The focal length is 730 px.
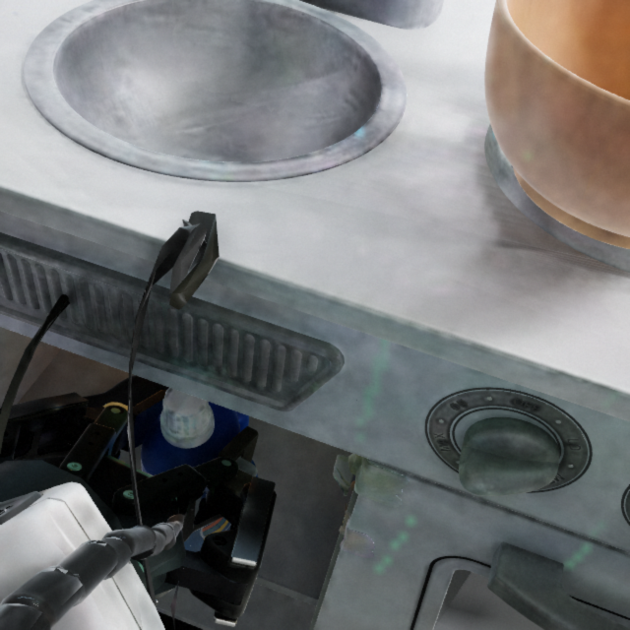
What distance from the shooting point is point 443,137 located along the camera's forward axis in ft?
1.011

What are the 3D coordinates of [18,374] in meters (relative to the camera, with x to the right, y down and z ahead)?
(-0.102, 0.021, 0.250)

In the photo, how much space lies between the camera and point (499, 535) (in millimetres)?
305

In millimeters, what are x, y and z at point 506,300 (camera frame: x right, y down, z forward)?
(64, -5, 244)

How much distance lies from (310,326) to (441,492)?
0.097 m

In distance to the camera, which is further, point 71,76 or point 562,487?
point 71,76

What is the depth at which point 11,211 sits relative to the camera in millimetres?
259

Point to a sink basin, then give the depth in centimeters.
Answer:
(171, 108), 37.7 centimeters

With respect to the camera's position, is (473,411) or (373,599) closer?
(473,411)

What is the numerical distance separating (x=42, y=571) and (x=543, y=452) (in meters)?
0.183

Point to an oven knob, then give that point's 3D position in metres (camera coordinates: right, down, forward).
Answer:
(497, 465), at (0.064, 0.052, 0.254)

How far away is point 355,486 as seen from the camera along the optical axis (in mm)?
315

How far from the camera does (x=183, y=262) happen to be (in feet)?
0.702

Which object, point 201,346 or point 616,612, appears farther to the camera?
point 616,612

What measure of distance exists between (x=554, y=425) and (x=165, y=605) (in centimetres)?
38.0

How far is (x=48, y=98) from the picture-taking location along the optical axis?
29.0cm

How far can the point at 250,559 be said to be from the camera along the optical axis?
0.882ft

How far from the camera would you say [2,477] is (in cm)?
23.9

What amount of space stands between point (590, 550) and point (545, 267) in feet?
0.392
